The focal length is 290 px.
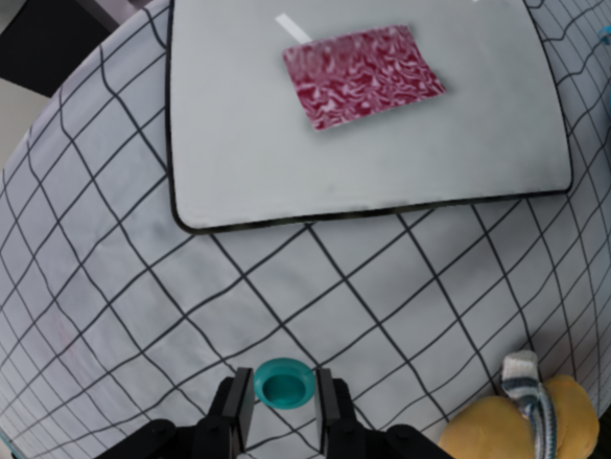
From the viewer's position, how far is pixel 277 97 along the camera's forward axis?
0.15 m

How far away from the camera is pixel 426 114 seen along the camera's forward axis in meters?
0.15

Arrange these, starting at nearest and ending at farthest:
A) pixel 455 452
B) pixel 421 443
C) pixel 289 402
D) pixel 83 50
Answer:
pixel 421 443
pixel 289 402
pixel 455 452
pixel 83 50

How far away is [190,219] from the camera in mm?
153

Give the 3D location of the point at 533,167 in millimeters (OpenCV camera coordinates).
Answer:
(165, -43, 159)

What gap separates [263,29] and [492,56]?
0.533ft

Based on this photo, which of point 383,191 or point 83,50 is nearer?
point 383,191

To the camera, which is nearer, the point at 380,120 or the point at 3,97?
the point at 380,120

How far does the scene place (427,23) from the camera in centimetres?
14.8

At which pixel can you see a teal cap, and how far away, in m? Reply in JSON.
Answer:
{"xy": [274, 380], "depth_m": 0.118}

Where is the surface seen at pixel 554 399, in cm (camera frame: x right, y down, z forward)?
(22.0, 15.0, 15.3)

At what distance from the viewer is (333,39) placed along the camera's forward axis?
0.464ft

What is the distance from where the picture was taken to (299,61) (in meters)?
0.14

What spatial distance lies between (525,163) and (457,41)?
0.321ft

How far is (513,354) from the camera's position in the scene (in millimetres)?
165

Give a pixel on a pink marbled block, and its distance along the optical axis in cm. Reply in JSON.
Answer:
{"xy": [329, 84], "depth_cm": 14.9}

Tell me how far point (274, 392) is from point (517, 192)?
19.4 centimetres

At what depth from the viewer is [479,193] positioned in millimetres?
158
